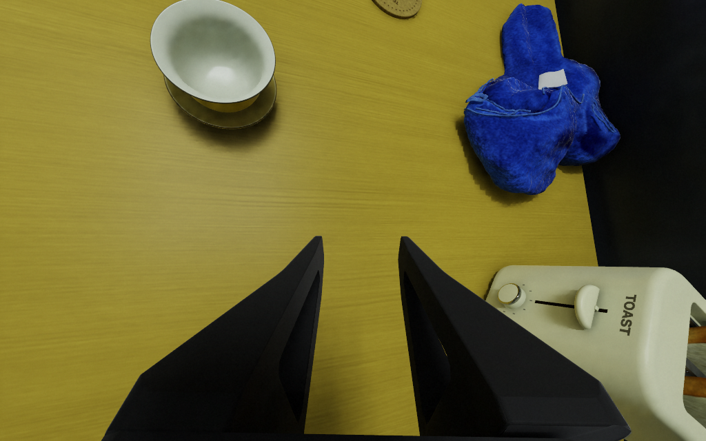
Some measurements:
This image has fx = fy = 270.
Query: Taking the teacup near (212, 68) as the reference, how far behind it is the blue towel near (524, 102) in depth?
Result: 8.3 centimetres
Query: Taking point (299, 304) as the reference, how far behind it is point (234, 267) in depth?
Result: 17.4 centimetres
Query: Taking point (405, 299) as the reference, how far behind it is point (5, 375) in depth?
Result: 8.2 centimetres
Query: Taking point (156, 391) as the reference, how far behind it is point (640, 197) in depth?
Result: 37.0 centimetres
